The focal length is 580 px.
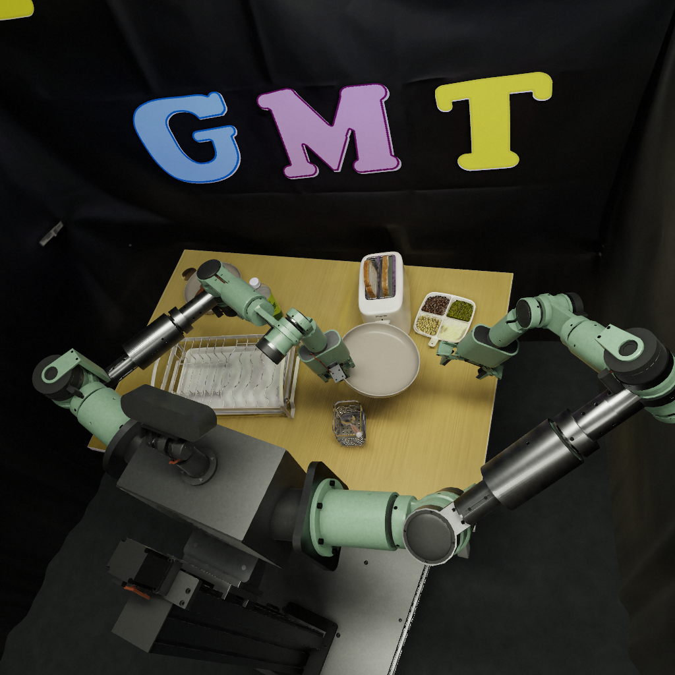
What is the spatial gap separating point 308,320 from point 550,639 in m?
1.505

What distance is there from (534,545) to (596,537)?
21.3 centimetres

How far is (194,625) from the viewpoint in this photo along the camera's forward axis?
3.439ft

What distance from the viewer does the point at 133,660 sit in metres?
2.177

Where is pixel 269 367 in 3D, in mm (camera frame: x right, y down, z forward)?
(-213, 94, 1815)

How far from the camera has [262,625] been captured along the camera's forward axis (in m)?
1.248

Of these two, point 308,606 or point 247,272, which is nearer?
point 308,606

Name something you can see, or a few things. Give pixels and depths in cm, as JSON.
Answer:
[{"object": "white divided dish", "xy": [451, 298], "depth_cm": 178.0}, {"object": "wire dish rack", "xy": [283, 395], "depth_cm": 163.6}, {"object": "wire cutlery basket", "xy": [350, 437], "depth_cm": 163.0}, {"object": "plate", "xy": [383, 362], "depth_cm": 147.4}]

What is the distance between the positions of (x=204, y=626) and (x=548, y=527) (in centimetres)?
142.0

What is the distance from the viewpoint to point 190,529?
2.397 metres

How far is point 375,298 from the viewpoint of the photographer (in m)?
1.673

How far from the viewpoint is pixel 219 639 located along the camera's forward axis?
3.776 feet

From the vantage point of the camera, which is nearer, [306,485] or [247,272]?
[306,485]

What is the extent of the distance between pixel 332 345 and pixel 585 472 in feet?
4.570

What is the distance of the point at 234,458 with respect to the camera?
39.57 inches

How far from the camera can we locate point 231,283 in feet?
4.021

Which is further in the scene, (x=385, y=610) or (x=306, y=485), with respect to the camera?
(x=385, y=610)

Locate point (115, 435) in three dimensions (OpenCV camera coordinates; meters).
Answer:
(-0.421, 0.186, 1.103)
